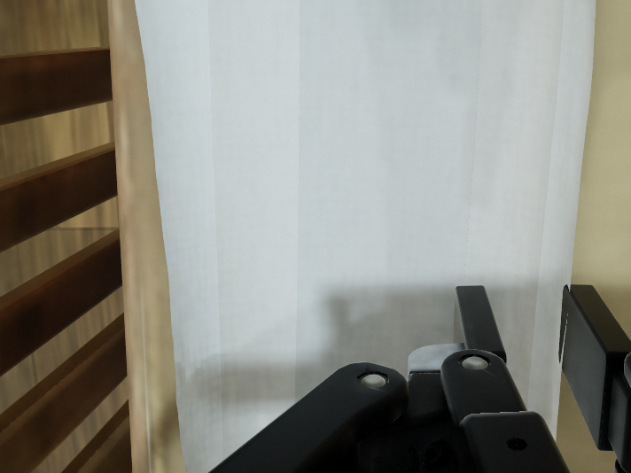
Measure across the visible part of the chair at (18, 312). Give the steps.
Real size ≈ 2.5 cm
Edges: (5, 294), (43, 344)
Size in the image = √((43 - 5)² + (344 - 294)²) = 63 px
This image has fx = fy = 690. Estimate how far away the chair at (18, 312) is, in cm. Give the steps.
Distance = focal length × real size / size in the image = 690 × 2.5 / 63 = 27.4 cm
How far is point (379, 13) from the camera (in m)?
0.185
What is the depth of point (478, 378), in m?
0.120
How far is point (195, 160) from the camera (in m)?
0.178
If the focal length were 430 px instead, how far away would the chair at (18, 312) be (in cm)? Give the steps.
Distance = focal length × real size / size in the image = 430 × 2.5 / 63 = 17.1 cm
